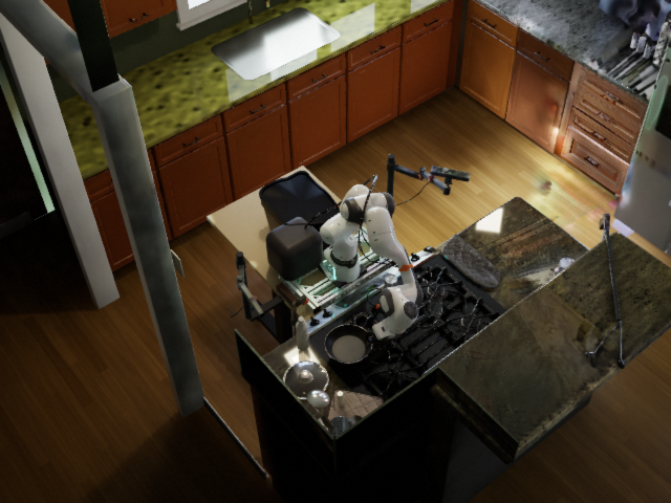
(1) Estimate the distance between the camera and the gray quilted oven mitt at (463, 263). In cm, please.
Solution: 413 centimeters
(2) Need depth of the ladle at (323, 401) from the camera. In cm, please.
Solution: 333 centimeters
(3) Judging from the image, how far is the ladle at (323, 401) from the pan at (339, 346)? In cm, please.
Solution: 49 centimeters
(4) Depth-wise, the spot at (361, 458) or the spot at (87, 387): which comes first?
Solution: the spot at (361, 458)
(5) Does the spot at (481, 381) or the spot at (257, 86) sit farther from the camera?
Solution: the spot at (257, 86)
(6) please estimate depth for the pan at (339, 346)
In cm, please.
Solution: 379 centimeters
